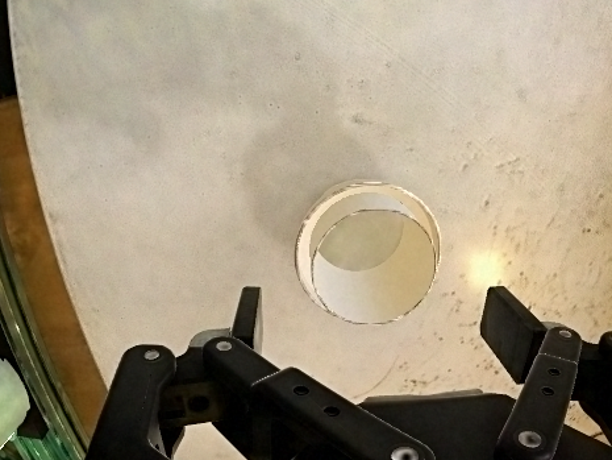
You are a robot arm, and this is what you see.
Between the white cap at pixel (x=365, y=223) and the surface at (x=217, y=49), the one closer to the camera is the surface at (x=217, y=49).
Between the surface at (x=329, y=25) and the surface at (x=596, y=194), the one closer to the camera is the surface at (x=329, y=25).
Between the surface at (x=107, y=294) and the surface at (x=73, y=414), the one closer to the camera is the surface at (x=107, y=294).
